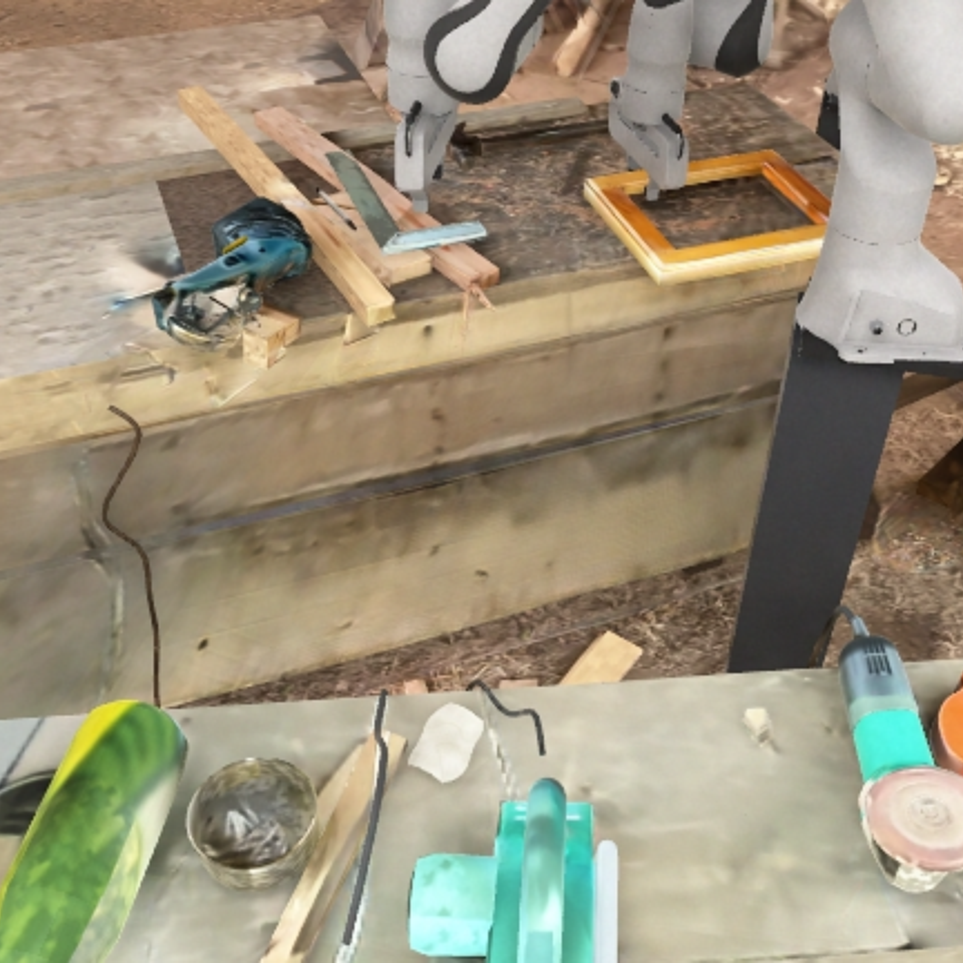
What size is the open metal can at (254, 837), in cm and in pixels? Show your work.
True span ≈ 11.1 cm
Opposite edges: (254, 757), (254, 891)
Span in the image = 891 - 757 = 134 px
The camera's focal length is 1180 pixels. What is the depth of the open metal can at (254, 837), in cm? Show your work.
Depth = focal length × true span / span in the image = 1180 × 11.1 / 134 = 97.7 cm
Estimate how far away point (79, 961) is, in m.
0.862
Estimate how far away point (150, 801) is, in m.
0.959
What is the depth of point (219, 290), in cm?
145.7
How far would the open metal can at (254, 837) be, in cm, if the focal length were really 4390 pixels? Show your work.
Depth = focal length × true span / span in the image = 4390 × 11.1 / 134 = 363.6 cm
